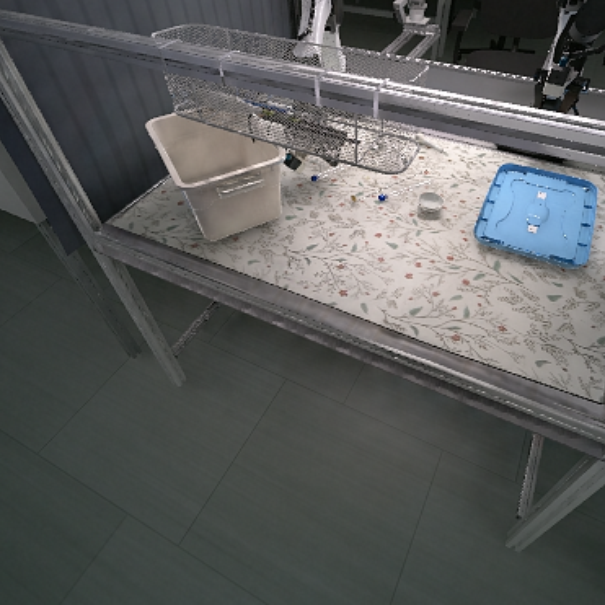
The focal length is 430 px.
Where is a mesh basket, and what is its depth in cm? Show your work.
Position in the image: (273, 137)
Edge pixels: (276, 144), (295, 40)
Size in the image = √((295 − 276)² + (144 − 40)²) = 106 px
Actual size ≈ 15.1 cm
Distance from the camera = focal length × actual size ÷ size in the image = 430 × 15.1 ÷ 106 = 61.3 cm
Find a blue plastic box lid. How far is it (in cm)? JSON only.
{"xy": [538, 220], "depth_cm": 101.6}
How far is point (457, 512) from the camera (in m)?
1.297
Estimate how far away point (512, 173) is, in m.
1.149
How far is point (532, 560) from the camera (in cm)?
121.3
